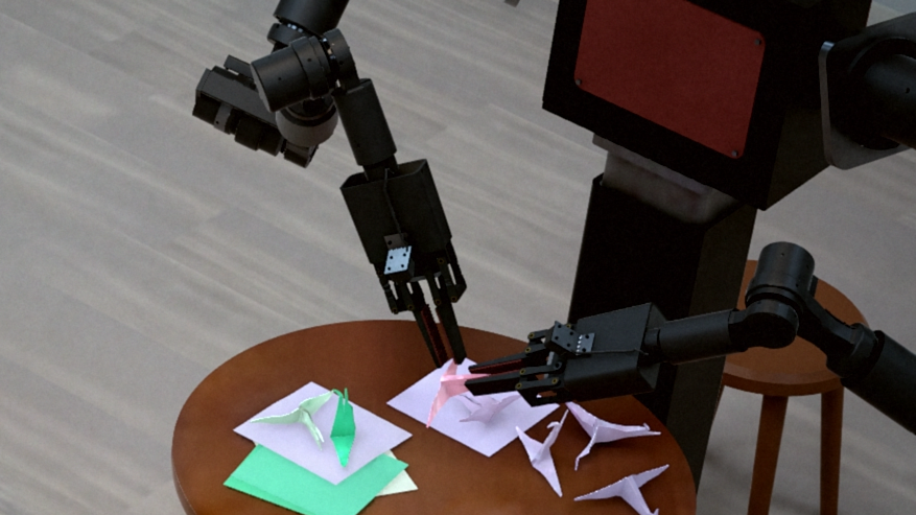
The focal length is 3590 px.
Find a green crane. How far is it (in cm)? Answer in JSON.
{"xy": [343, 441], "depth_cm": 403.7}
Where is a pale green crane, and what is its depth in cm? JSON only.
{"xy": [305, 406], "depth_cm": 406.2}
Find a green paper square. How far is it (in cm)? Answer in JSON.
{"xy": [253, 472], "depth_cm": 397.5}
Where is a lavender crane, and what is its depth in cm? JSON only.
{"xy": [625, 485], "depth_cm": 401.7}
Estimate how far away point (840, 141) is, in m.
4.02
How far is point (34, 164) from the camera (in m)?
5.62
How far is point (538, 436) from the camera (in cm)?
411.1
